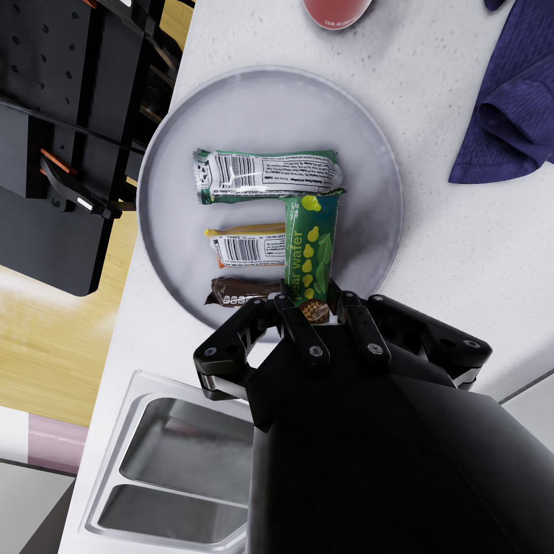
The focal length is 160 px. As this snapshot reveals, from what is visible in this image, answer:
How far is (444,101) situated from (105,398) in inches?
23.26

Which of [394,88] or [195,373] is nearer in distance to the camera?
[394,88]

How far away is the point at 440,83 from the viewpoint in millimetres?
139

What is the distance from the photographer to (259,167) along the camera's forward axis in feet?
0.442

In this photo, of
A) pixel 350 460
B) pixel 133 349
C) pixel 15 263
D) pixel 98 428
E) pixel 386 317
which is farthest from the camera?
pixel 98 428

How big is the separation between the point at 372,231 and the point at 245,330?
0.167 m

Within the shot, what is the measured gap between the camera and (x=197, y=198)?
16.7 centimetres

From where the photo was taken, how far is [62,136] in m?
0.204

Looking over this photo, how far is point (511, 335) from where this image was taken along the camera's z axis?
240 millimetres

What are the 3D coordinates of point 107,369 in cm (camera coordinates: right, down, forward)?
(-26.7, 14.5, 26.0)

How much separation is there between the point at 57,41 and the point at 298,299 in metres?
0.371

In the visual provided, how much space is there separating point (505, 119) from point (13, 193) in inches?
22.74

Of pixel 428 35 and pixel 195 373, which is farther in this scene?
pixel 195 373

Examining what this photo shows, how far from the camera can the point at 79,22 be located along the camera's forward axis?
6.68 inches

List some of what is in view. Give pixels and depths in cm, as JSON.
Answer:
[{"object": "green yellow snack bar", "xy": [312, 273], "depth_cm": 14.5}]

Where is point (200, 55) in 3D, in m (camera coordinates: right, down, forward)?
(-0.061, -0.177, 0.132)

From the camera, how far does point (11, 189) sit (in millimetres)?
207

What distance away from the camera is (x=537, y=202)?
17.3 cm
